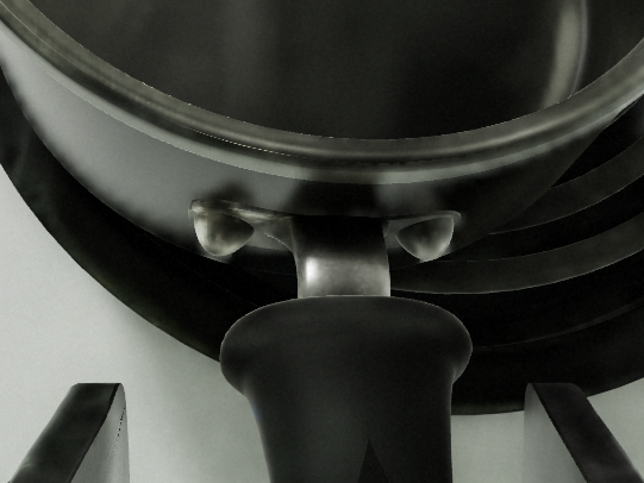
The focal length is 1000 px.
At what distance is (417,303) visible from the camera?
0.144m

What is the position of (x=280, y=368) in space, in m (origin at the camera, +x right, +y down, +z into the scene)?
(-0.006, 0.017, 0.137)

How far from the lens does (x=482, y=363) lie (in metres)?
0.221

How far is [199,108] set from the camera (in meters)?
0.146

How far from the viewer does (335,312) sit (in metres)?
0.140

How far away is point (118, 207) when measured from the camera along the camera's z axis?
199 millimetres

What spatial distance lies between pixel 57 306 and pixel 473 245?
114 mm

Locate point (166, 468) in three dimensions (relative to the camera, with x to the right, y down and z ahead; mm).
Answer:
(-32, 47, 210)

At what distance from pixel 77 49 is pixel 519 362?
123 millimetres

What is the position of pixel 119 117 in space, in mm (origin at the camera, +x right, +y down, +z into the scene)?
(-30, -19, 148)

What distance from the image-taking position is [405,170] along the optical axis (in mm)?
147

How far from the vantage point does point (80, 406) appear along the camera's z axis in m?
0.126

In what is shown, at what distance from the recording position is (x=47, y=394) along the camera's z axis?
0.211 m

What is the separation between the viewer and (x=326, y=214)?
0.169 metres
